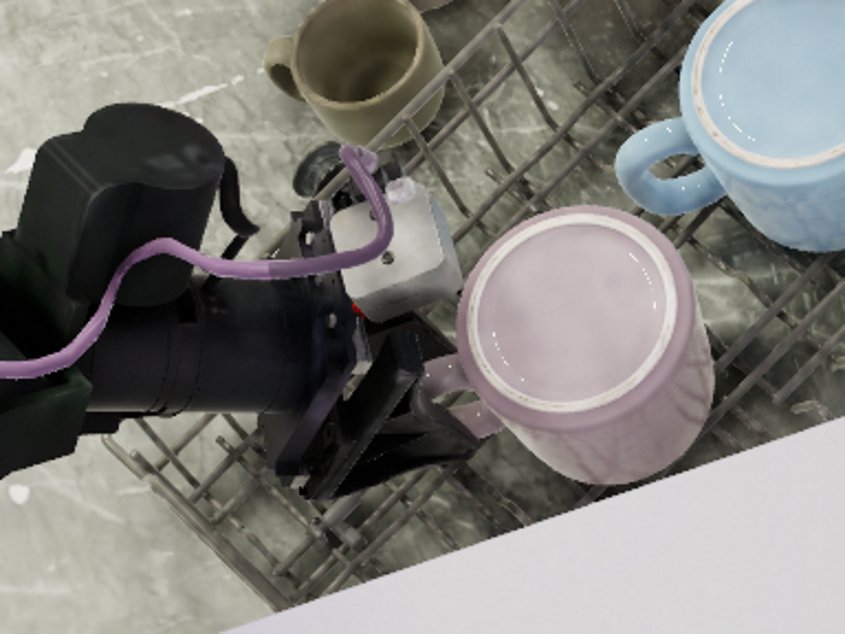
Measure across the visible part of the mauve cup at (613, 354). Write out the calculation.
Physical span ≈ 11.9 cm
Endpoints: (466, 281), (710, 403)
Apparent span = √((710 − 466)² + (403 − 281)²) = 273 px
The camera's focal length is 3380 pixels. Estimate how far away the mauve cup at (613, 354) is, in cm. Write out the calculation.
Depth = focal length × physical span ÷ apparent span = 3380 × 11.9 ÷ 273 = 147.3 cm
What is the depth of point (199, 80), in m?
1.646
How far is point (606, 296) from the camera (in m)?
1.423
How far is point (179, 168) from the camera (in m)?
1.304
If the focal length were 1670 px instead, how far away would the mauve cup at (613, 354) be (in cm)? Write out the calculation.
Depth = focal length × physical span ÷ apparent span = 1670 × 11.9 ÷ 273 = 72.8 cm
